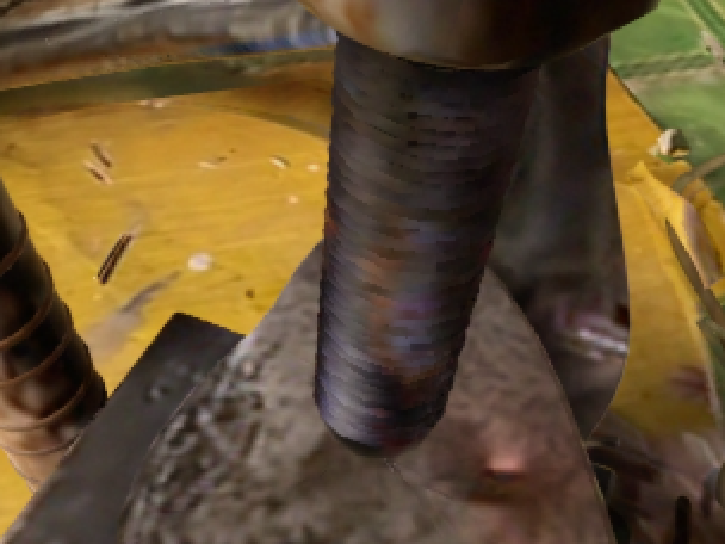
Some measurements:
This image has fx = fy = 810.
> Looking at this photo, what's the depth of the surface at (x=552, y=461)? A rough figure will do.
Depth: 15 cm.
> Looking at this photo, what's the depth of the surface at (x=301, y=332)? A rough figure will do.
Depth: 17 cm.
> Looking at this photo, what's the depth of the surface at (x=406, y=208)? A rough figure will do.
Depth: 8 cm.
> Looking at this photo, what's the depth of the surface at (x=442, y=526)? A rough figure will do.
Depth: 14 cm.
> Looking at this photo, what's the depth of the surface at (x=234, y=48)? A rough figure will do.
Depth: 38 cm.
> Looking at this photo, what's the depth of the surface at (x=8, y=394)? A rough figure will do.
Depth: 17 cm.
